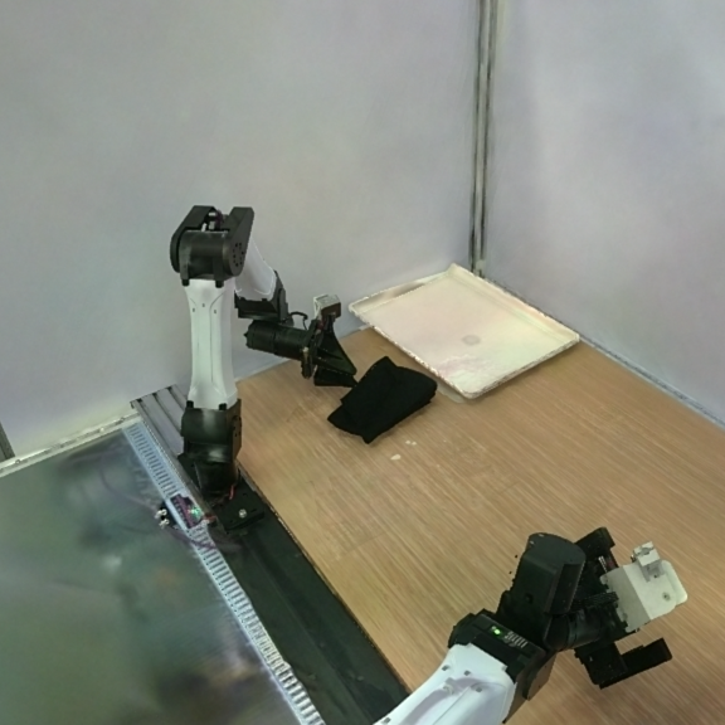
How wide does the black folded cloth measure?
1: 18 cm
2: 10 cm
2: 10 cm
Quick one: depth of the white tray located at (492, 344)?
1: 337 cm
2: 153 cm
2: 153 cm
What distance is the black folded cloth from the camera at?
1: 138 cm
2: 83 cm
1: 138 cm
